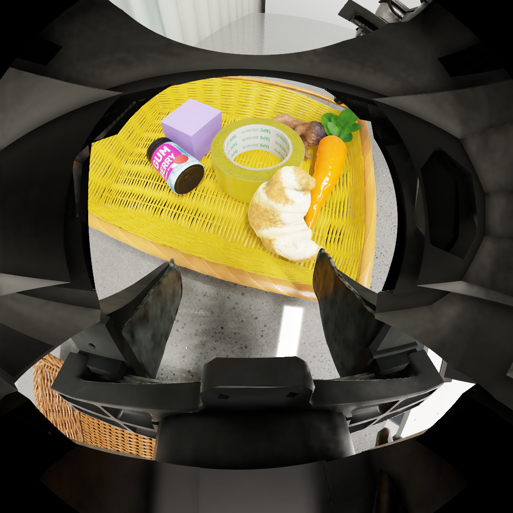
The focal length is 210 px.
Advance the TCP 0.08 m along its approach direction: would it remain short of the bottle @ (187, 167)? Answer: yes
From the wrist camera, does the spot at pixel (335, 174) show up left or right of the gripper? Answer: right
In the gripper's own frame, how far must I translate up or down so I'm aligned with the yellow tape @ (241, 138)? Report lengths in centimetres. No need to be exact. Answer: 9 up
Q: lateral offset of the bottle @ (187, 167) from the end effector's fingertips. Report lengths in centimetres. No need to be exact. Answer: 6 to the left
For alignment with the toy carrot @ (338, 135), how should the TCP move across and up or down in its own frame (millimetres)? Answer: 127 to the right / 99 up
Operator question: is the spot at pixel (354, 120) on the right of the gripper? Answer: yes
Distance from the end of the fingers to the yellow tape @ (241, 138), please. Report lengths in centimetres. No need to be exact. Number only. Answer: 20
